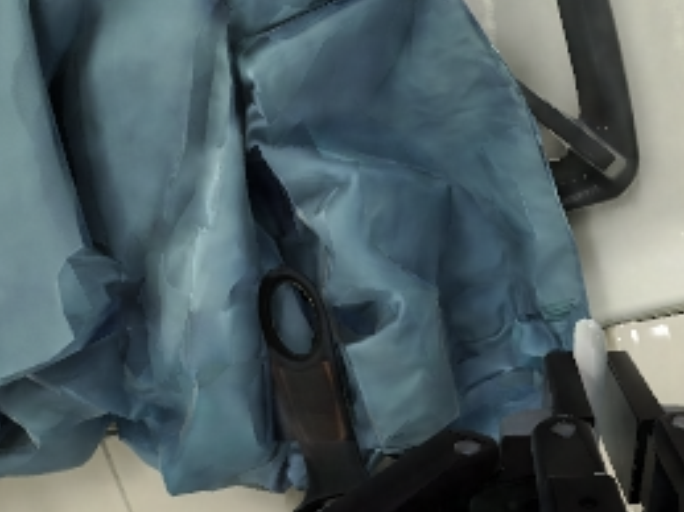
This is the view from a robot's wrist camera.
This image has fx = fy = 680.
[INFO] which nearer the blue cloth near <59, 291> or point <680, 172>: the blue cloth near <59, 291>
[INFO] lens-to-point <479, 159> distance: 23.9 cm
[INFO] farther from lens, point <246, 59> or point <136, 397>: point <136, 397>
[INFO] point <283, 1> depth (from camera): 20.5 cm
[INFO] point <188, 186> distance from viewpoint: 20.9 cm
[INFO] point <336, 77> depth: 21.5 cm
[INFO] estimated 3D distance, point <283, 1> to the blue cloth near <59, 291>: 11.1 cm
